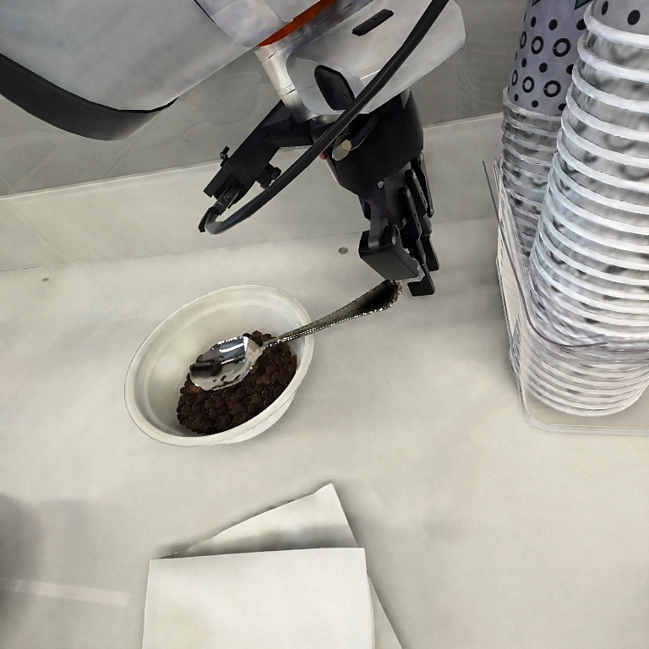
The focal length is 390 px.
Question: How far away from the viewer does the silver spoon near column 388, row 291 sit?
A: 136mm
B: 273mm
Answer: B: 273mm

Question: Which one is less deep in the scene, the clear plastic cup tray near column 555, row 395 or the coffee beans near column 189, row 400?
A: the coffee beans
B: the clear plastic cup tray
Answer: B: the clear plastic cup tray

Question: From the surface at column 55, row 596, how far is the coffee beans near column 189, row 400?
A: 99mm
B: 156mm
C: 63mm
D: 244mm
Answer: B: 156mm

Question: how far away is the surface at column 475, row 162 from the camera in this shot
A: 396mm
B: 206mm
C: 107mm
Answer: A: 396mm

